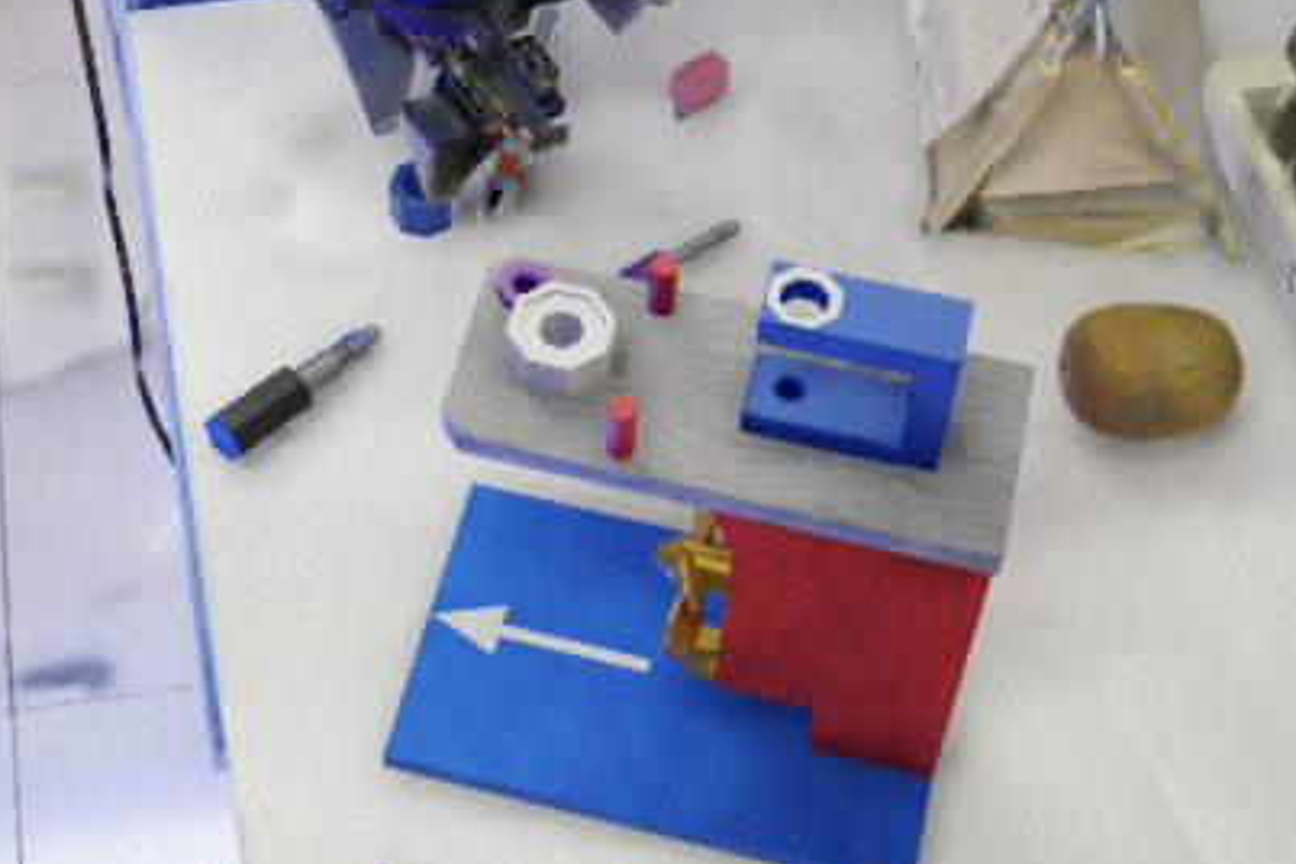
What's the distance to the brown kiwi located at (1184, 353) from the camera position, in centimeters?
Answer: 101.8 cm or so.
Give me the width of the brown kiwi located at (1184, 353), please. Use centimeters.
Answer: 7.2 cm or so.
